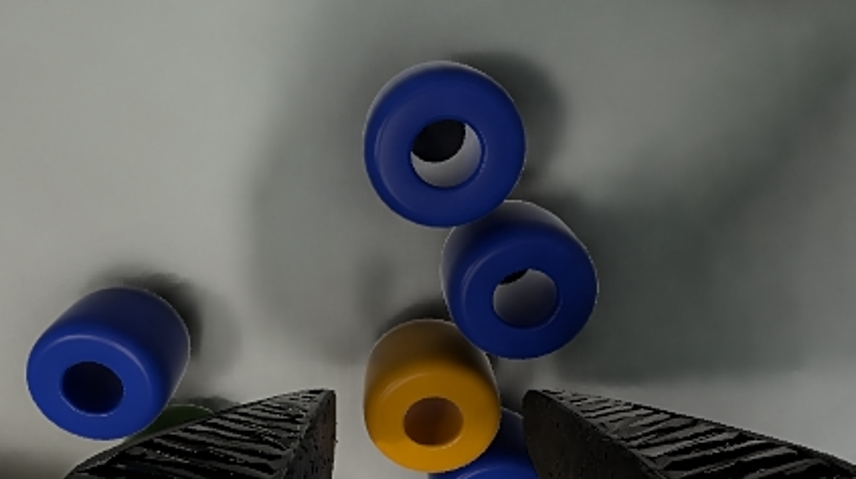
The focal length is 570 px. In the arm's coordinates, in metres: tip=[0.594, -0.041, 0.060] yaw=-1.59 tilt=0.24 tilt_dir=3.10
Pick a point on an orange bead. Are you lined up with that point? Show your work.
Orange bead: pixel (411, 413)
Going straight down, the gripper lands at: (423, 365)
Gap right in the image ~ -0.003 m
Gap up in the image ~ -0.005 m
Image right, in the arm's axes = (cos(yaw), sin(yaw)) = (cos(-1.59), sin(-1.59)) = (-0.019, -1.000)
Image up, in the arm's axes = (-sin(yaw), cos(yaw)) = (1.000, -0.019)
Move = gap right * image right + gap up * image up = -0.003 * (-0.019, -1.000) + (-0.005) * (1.000, -0.019) = (-0.005, 0.003) m
New position = tip + move = (0.594, -0.041) + (-0.005, 0.003) = (0.589, -0.038) m
Length of the move = sqrt((-0.005)**2 + 0.003**2) = 0.006 m
Lined up (within 0.02 m)? 0.006 < 0.02, so yes
